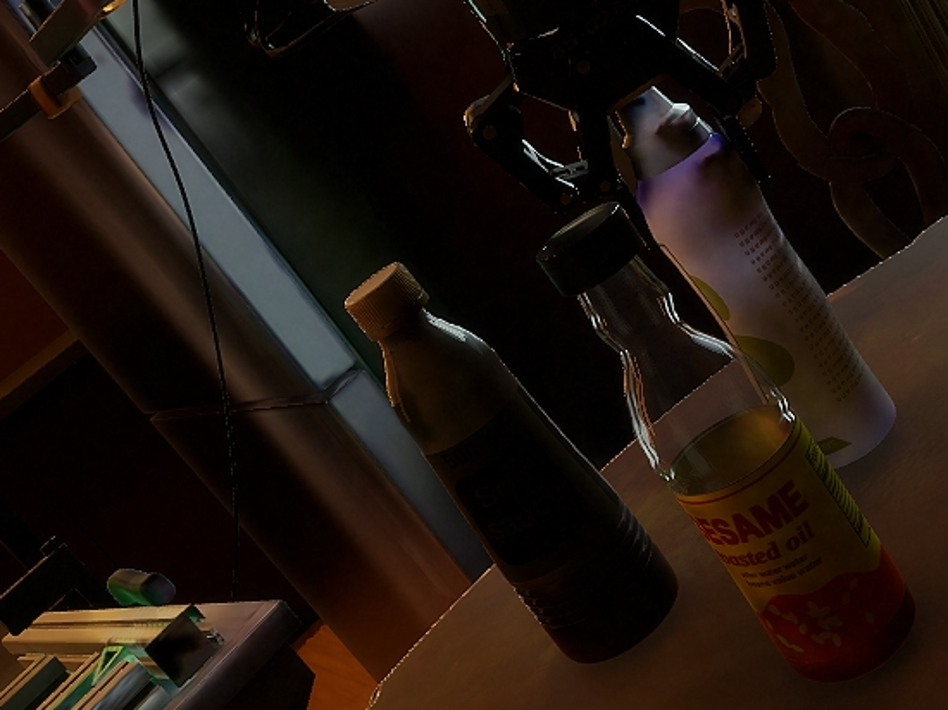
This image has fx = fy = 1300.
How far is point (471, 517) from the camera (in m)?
0.603
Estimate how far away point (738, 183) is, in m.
0.585
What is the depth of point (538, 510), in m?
0.590
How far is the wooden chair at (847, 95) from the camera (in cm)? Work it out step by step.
True size ≈ 13.6 cm
Edges: (781, 138), (900, 62)
Size in the image = √((900 − 781)² + (138 − 62)²) = 141 px
Depth = focal length × true size / size in the image = 1300 × 13.6 / 141 = 125.4 cm
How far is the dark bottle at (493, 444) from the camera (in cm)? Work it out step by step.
True size ≈ 18.5 cm
Edges: (403, 324), (641, 641)
Size in the image = √((641 − 403)² + (641 − 324)²) = 396 px
Depth = focal length × true size / size in the image = 1300 × 18.5 / 396 = 60.7 cm
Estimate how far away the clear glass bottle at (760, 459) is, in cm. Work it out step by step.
True size ≈ 5.3 cm
Edges: (686, 510), (806, 428)
Size in the image = √((806 − 686)² + (510 − 428)²) = 145 px
Depth = focal length × true size / size in the image = 1300 × 5.3 / 145 = 47.5 cm
